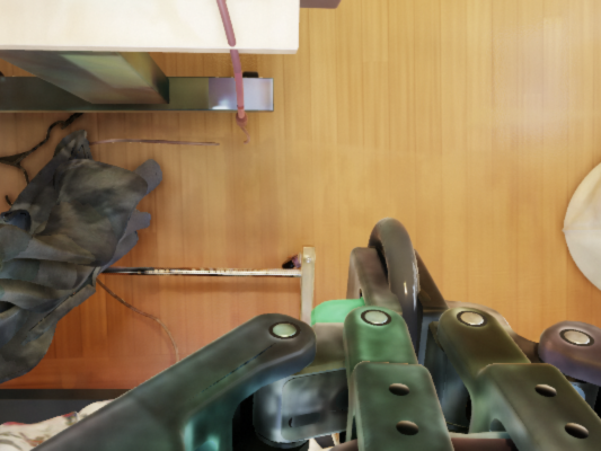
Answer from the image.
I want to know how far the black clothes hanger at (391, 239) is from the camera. 15 cm.
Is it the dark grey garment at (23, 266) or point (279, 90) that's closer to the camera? The dark grey garment at (23, 266).
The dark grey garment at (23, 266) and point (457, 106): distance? 98 cm.
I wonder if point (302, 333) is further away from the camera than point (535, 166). No.
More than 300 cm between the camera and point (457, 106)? No.
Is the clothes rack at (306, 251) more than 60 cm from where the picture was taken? Yes.
